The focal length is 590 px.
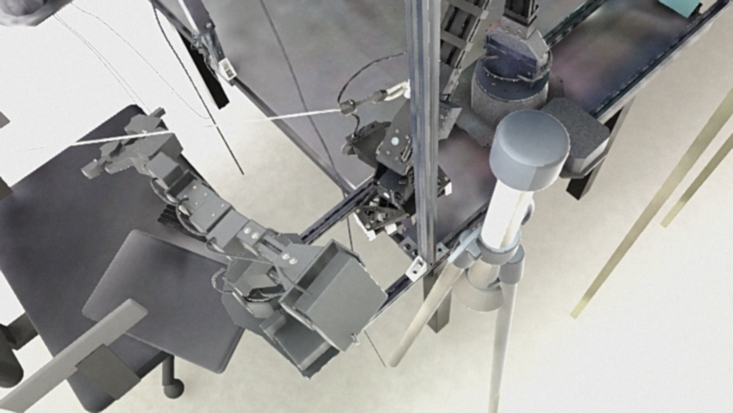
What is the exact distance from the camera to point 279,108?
3.757 ft

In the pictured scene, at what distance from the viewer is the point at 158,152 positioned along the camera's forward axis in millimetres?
772

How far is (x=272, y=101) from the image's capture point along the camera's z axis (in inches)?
45.44

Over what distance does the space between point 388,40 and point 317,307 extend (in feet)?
2.425

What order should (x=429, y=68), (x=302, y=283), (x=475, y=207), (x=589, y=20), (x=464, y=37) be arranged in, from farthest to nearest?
(x=589, y=20)
(x=475, y=207)
(x=464, y=37)
(x=302, y=283)
(x=429, y=68)

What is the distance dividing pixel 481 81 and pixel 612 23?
1.184 ft

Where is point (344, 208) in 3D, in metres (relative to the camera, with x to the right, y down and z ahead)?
(-0.038, 0.004, 1.011)

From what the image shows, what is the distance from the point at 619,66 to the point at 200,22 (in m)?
0.784

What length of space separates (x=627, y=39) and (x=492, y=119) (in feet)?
1.141

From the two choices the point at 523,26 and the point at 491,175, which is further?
the point at 491,175

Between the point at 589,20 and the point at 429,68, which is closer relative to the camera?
the point at 429,68

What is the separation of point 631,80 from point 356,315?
0.745 meters

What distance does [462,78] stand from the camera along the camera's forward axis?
3.621ft

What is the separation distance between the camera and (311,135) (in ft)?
3.640

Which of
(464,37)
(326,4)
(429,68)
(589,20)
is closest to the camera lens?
(429,68)

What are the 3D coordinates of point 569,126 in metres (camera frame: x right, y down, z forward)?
(0.336, -0.132, 0.981)

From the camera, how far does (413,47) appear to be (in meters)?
0.505

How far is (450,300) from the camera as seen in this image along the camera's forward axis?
58.03 inches

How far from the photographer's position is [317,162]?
109.0cm

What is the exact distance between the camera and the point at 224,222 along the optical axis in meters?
0.710

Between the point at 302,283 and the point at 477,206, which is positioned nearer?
the point at 302,283

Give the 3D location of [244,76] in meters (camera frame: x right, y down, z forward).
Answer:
(-0.245, -0.262, 1.191)

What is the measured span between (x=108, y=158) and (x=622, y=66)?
0.910 metres
